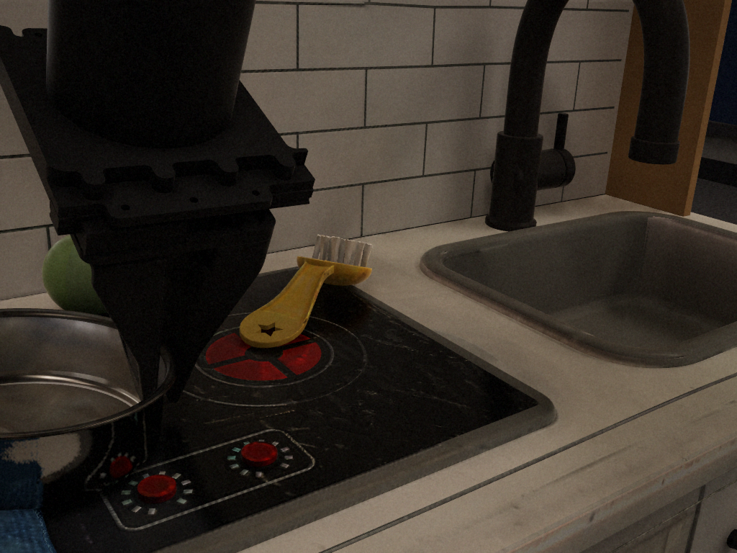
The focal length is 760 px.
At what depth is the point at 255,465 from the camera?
259 millimetres

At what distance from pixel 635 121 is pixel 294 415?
1.458ft

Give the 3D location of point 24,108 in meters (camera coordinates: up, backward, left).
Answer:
(0.049, -0.221, 0.100)

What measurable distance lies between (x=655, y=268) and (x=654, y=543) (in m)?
0.32

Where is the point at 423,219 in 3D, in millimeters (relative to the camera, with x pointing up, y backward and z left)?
(40, -543, -39)

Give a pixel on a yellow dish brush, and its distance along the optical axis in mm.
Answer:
(286, 309), 368 mm

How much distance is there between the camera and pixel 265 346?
343mm

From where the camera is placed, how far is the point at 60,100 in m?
0.22

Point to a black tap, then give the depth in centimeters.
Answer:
[562, 116], 55.0 centimeters

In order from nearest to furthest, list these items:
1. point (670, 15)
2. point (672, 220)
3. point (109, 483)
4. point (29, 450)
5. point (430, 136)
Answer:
point (29, 450)
point (109, 483)
point (670, 15)
point (430, 136)
point (672, 220)

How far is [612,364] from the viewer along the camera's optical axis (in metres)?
0.35

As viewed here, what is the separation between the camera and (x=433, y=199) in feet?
1.78

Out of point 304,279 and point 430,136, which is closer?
point 304,279

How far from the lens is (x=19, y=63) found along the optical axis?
236mm

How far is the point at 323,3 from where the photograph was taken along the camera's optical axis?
44.5 centimetres

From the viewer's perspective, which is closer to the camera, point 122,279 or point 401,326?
point 122,279

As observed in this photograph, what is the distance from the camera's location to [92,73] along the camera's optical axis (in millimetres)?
210

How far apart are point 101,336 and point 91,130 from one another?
101 mm

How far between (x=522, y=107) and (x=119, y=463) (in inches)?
14.75
